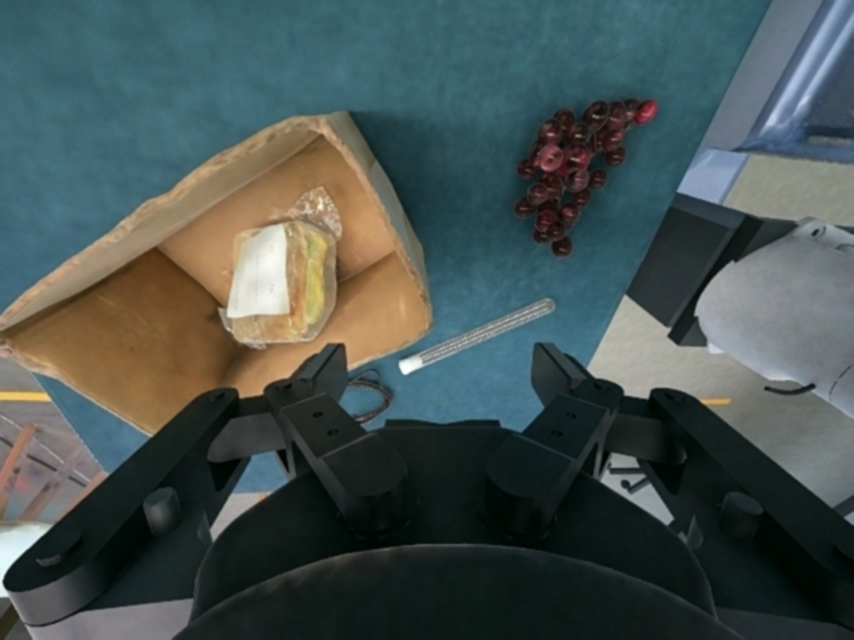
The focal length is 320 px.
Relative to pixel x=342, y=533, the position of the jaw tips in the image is higher.
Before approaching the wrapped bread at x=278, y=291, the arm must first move 12.8cm to the left and 0.8cm up.
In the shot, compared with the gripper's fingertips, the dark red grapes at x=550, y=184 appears higher.
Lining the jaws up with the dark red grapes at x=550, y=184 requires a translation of 10.3cm to the right and 9.3cm up.
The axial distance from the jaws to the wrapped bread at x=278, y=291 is 11.1cm.
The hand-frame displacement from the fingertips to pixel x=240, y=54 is 14.9cm to the left, 18.2cm up and 14.7cm forward.
